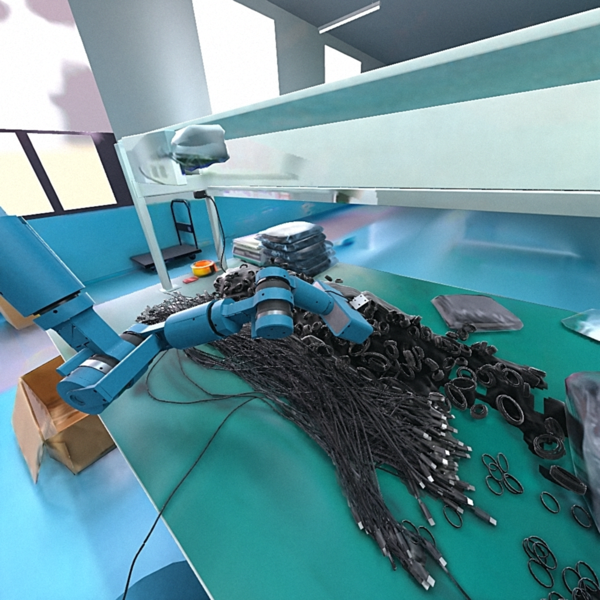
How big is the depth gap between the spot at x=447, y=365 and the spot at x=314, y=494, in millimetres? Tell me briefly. Something like 233 millimetres.
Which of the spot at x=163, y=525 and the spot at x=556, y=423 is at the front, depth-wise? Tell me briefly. The spot at x=556, y=423, by the look of it.
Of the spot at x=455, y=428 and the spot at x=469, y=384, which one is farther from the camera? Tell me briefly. The spot at x=469, y=384.
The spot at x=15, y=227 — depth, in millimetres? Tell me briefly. 337 millimetres or so.
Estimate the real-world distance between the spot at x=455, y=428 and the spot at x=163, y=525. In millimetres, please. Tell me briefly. 1176 millimetres
